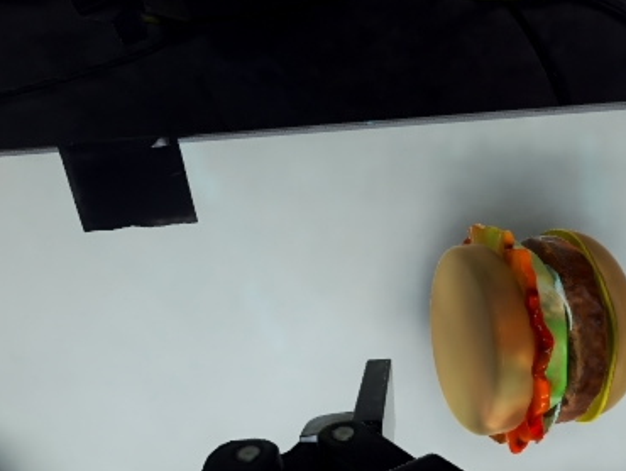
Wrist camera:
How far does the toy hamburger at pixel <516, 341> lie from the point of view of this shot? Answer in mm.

Its depth is about 150 millimeters.

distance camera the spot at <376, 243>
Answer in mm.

Estimated at 229 millimeters.

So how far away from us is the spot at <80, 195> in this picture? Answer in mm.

Roughly 247 millimeters.

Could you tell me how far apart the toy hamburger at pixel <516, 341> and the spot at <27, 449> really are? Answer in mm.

Around 255 millimeters, point to point.

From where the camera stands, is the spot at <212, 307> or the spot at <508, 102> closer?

The spot at <212, 307> sits closer.

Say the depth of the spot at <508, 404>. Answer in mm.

Looks like 153 millimeters.

